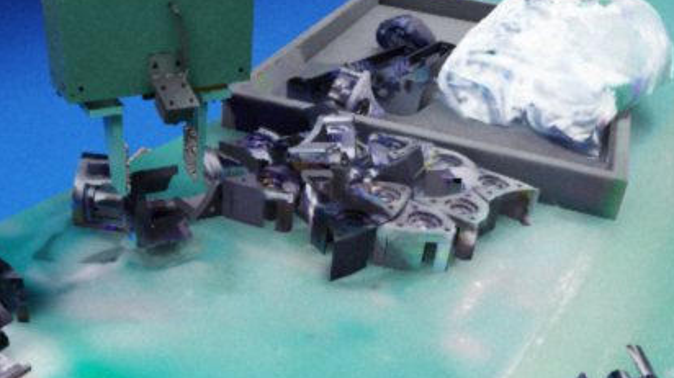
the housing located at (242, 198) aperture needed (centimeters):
6.9
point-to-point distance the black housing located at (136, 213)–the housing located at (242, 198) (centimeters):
10.3
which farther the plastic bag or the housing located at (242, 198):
plastic bag
